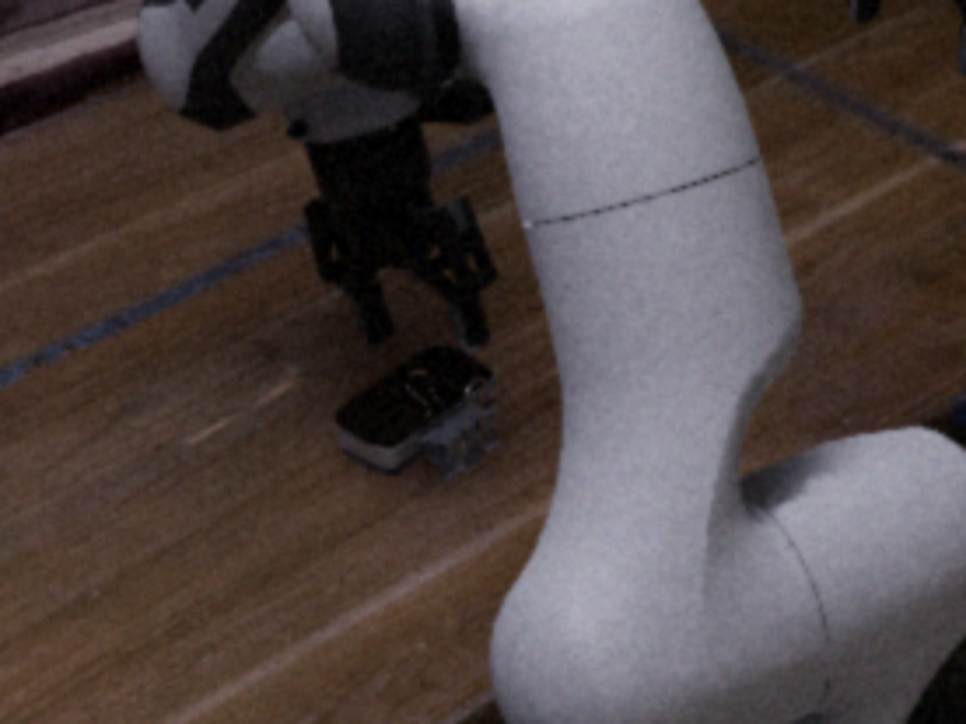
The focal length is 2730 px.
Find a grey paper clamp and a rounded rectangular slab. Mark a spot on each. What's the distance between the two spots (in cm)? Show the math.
Grey paper clamp: at (467, 442), depth ≈ 181.5 cm
Rounded rectangular slab: at (379, 445), depth ≈ 179.8 cm
Difference in the image plane ≈ 5.5 cm
Depth difference = 181.5 - 179.8 = 1.7 cm
Straight-line distance = √(difference in the image plane² + depth difference²) = √(5.5² + 1.7²) = 5.8 cm
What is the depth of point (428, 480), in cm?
181.5
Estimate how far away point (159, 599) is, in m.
1.703
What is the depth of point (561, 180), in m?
1.166
